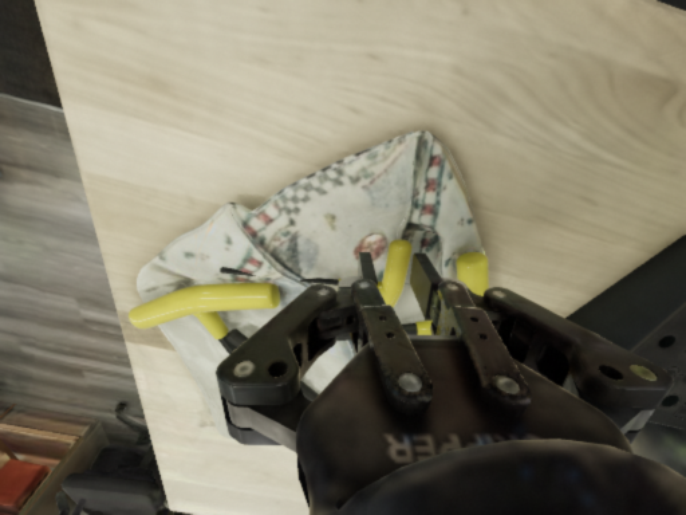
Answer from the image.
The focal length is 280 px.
the small yellow hex key at column 391, row 279 distance from the large yellow hex key at column 177, row 306:
15.8 centimeters
measured depth of the large yellow hex key at column 177, row 306:
20.9 centimeters
depth reading for the small yellow hex key at column 391, row 279:
18.9 centimeters
depth difference (point column 138, row 90 farther than point column 461, row 382):
7.4 centimeters
